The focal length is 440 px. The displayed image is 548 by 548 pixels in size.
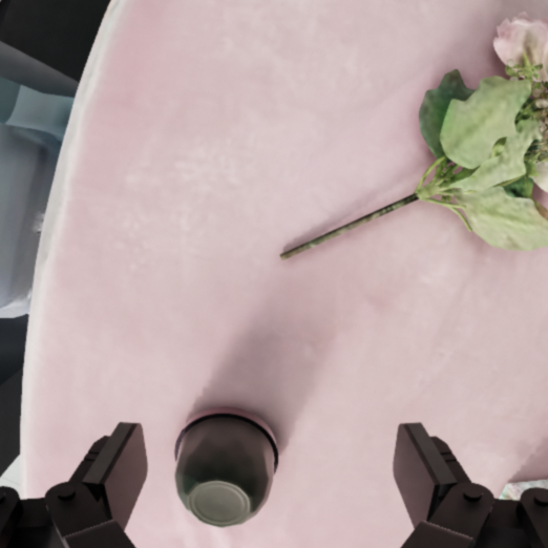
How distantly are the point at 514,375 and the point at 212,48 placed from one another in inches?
13.88

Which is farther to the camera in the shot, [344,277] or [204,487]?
[344,277]

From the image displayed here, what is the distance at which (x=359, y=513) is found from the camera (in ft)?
1.15

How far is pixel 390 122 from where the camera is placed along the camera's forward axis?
0.29 metres

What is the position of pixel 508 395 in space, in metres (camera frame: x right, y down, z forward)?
(0.205, 0.102, 0.333)

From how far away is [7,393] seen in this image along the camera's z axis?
0.46 m

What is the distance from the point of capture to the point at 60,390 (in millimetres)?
325

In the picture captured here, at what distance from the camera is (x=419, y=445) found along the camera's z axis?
0.385ft

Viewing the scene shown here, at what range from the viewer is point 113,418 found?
332 millimetres

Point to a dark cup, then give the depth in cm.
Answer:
(236, 467), 27.0 cm

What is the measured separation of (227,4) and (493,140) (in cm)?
20.6

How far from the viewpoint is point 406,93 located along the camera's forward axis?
288mm

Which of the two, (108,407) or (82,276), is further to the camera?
(108,407)

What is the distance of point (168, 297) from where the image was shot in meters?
0.31

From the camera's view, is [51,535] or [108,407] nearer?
[51,535]

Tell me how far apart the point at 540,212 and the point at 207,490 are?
31.6cm

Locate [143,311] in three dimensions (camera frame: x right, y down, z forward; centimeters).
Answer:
(-9.7, 2.7, 31.6)

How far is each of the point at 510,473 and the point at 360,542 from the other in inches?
6.32
